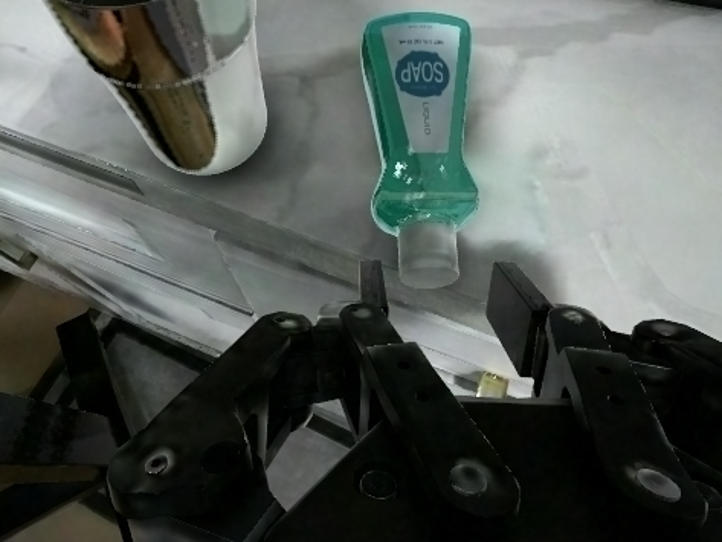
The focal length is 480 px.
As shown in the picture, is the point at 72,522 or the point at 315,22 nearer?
the point at 315,22

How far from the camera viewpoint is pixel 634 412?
0.086 metres

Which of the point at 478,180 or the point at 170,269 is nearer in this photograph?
the point at 478,180

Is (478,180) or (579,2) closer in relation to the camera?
(478,180)

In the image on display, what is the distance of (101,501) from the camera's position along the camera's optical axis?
38.94 inches

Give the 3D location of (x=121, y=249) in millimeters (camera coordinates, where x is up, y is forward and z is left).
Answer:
(19, 420, 220)

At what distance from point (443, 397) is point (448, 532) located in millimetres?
22

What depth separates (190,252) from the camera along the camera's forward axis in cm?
35.0

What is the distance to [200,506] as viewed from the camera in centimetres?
7.0

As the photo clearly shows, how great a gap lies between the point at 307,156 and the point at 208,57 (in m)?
0.080

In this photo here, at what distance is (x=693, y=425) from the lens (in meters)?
0.116

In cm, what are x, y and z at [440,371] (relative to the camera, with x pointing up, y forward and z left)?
(-7.9, 37.7, -6.0)

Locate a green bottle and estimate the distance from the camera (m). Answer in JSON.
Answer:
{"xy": [414, 49], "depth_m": 0.213}

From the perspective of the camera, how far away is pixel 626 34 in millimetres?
264

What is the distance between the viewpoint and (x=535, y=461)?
81 millimetres

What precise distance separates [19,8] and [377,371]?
12.16 inches

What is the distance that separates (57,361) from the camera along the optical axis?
1094 millimetres

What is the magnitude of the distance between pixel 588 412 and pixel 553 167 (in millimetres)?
171
